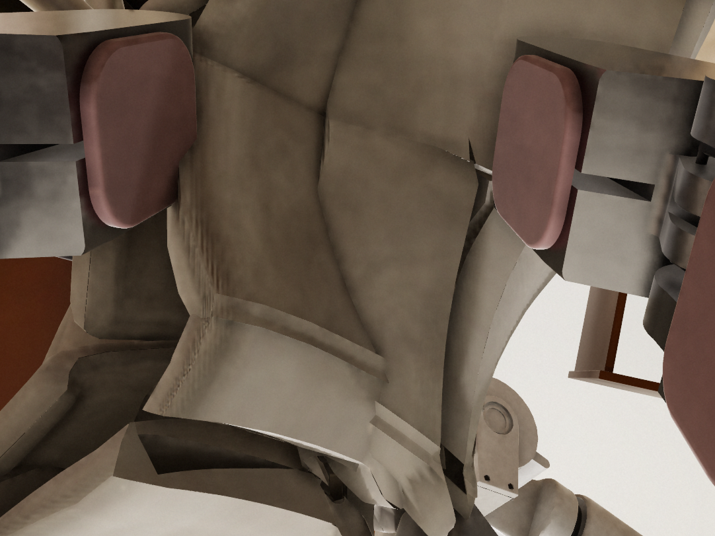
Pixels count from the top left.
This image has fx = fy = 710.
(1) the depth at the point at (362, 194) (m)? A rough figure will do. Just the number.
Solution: 0.16
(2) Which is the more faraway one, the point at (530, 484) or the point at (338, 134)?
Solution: point at (530, 484)
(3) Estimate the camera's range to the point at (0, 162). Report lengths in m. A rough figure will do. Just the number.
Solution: 0.10
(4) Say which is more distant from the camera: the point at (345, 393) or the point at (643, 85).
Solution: point at (345, 393)
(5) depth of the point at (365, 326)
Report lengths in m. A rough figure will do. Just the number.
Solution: 0.15
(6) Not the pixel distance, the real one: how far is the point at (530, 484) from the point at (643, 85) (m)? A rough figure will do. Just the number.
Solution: 0.60
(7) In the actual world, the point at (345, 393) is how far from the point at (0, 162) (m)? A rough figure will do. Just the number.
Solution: 0.08
